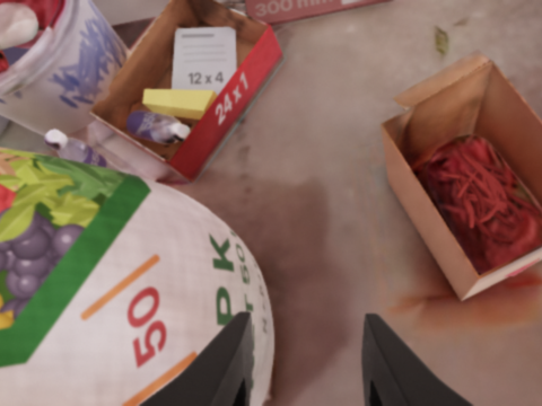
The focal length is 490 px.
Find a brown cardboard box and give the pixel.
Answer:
(455, 103)

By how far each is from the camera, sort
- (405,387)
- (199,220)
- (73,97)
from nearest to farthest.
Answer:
(405,387), (199,220), (73,97)

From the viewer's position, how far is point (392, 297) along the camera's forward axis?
0.830 metres

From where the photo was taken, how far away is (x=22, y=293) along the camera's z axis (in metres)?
0.386

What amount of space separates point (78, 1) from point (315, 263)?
613mm

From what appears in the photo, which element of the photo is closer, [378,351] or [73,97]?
[378,351]

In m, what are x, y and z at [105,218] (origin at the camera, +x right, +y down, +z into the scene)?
(-0.156, 0.014, 0.472)

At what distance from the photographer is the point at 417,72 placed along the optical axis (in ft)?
3.082

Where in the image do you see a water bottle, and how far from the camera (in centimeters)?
(148, 124), 93.8 centimeters

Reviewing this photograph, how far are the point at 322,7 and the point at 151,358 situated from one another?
82.1 centimetres

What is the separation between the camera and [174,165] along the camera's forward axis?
915mm

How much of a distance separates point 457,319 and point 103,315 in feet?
1.922

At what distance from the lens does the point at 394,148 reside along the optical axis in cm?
66.1

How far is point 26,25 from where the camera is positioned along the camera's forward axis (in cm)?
79.4

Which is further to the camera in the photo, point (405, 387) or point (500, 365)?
point (500, 365)

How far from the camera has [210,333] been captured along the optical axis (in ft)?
1.750

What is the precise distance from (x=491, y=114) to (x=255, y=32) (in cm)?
48.8

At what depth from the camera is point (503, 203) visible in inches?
29.10

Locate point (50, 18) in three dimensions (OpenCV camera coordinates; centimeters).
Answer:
(-36.6, -30.7, 83.3)
